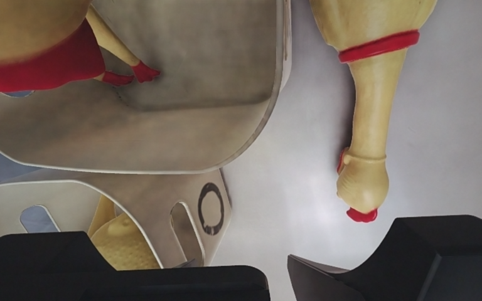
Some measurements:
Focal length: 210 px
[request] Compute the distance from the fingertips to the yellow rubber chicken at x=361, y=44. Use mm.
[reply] 172
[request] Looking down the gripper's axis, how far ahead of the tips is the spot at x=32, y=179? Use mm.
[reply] 54
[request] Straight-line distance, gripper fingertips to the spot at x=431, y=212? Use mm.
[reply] 214
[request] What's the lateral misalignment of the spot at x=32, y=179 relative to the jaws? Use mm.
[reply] 176 left
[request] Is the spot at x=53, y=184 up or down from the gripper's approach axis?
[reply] down
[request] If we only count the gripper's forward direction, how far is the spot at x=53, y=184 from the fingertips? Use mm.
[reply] 154
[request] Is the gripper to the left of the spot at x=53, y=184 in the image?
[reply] no
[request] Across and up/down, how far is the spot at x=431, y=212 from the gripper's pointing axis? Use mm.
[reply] 202 right / 18 down
